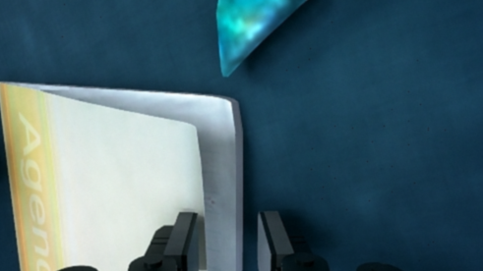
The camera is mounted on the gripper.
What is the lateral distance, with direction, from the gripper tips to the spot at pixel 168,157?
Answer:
0.8 inches left, roughly.
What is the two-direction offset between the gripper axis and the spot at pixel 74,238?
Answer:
Move 2.9 inches left and 0.8 inches down.
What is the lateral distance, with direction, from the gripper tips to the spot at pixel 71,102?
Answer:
2.6 inches left, roughly.
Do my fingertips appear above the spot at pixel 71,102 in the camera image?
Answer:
No.
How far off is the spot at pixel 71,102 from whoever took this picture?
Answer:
Roughly 7.0 inches.
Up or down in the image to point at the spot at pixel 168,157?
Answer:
Direction: up.
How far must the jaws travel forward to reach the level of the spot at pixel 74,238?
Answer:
Roughly 2.1 inches ahead of the tips.
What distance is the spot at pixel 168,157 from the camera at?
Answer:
Roughly 5.9 inches from the viewpoint.
